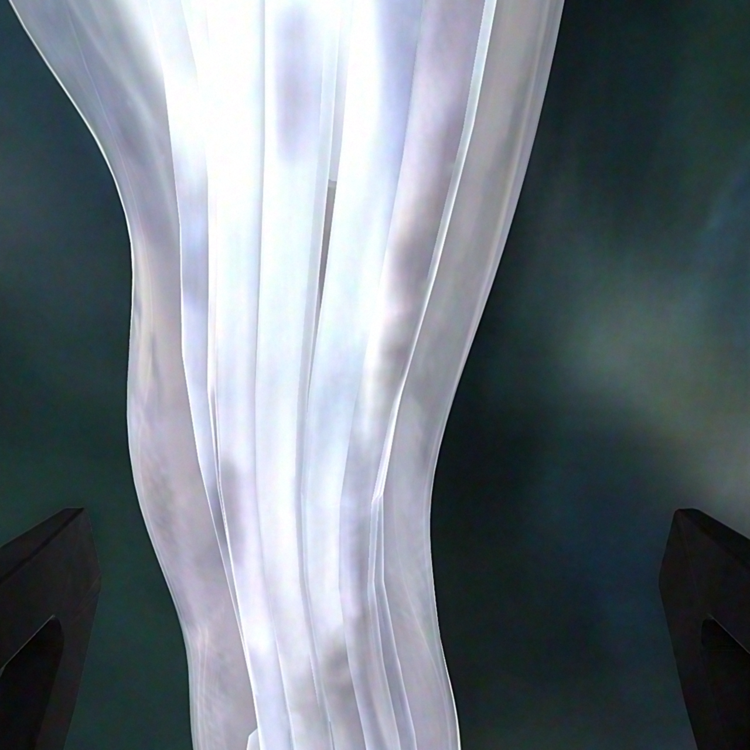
How much should the hand move up or down, in its own frame, to line up with point (x=607, y=74)? Answer in a sentence. I'd say 5.7 cm up.
How far to the left or right of where the gripper is pointing is point (x=607, y=74)? Tell me briefly. 3.0 cm to the right.
Would the gripper have to move left or right to meet point (x=92, y=653)? Tell me briefly. Going by the photo, left.
To line the tool tip up with point (x=92, y=653), do you move up or down in the image? Tell me briefly. Down, toward point (x=92, y=653).
In the left-right direction, how far is point (x=661, y=447) from the fingers? Tell me briefly. Maybe 4.9 cm to the right.
How far ahead along the tool axis is point (x=92, y=653) from the TCP? Tell me briefly. Estimated 2.7 cm.
